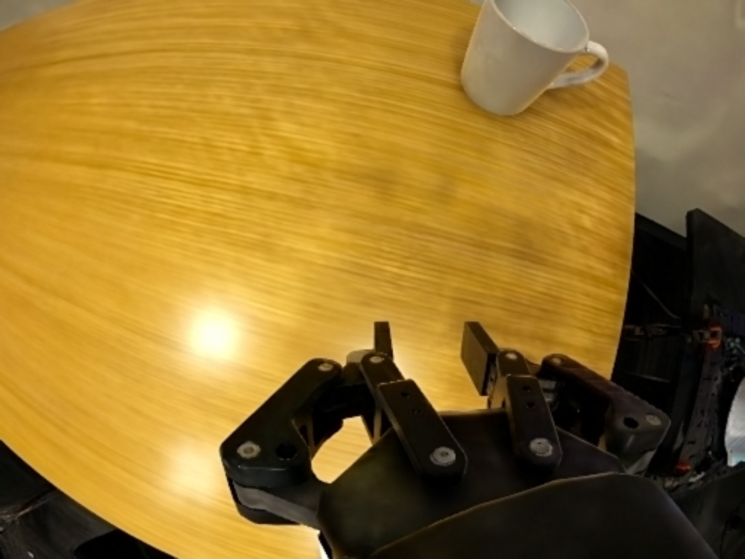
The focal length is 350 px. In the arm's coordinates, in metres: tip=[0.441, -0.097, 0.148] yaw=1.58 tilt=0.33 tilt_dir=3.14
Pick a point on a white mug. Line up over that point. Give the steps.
White mug: at (512, 42)
Spot straight below the gripper: (399, 321)
Gap right in the image ~ 0.075 m
Gap up in the image ~ 0.210 m
Image right, in the arm's axes = (cos(yaw), sin(yaw)) = (cos(1.58), sin(1.58)) = (-0.009, 1.000)
Image up, in the arm's axes = (-sin(yaw), cos(yaw)) = (-1.000, -0.009)
Move = gap right * image right + gap up * image up = 0.075 * (-0.009, 1.000) + 0.210 * (-1.000, -0.009) = (-0.211, 0.073) m
New position = tip + move = (0.441, -0.097) + (-0.211, 0.073) = (0.230, -0.024) m
Distance to move = sqrt((-0.211)**2 + 0.073**2) = 0.223 m
Lined up before the move (within 0.02 m)? 0.223 >= 0.02, so no
